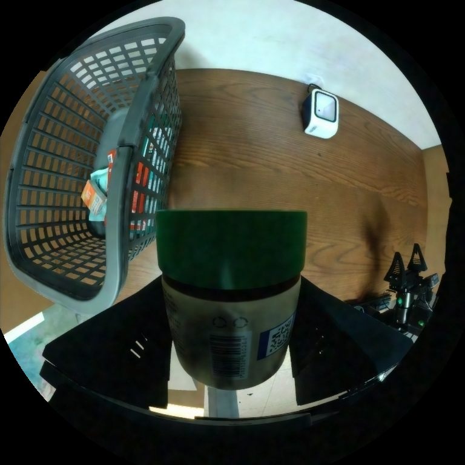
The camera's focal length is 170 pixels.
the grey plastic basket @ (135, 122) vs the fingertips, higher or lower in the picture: higher
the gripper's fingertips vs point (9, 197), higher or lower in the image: lower
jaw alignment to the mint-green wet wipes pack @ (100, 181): 0.31 m left, 0.02 m up
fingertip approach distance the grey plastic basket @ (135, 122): 0.08 m
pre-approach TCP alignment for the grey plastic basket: 0.09 m left, 0.10 m up
